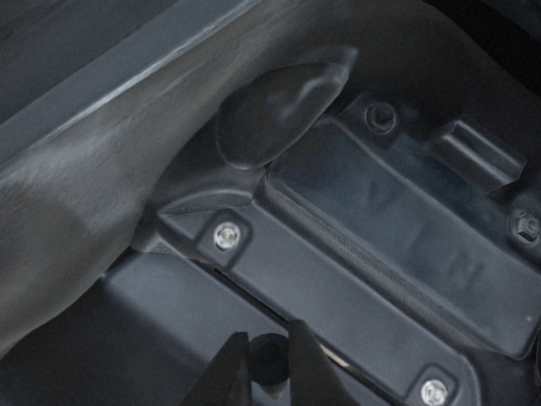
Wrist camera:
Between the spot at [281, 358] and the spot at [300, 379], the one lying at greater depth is the spot at [281, 358].
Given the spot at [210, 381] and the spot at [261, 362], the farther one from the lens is the spot at [261, 362].
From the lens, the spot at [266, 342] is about 11.4 cm away.
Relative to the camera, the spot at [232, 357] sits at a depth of 9.7 cm.
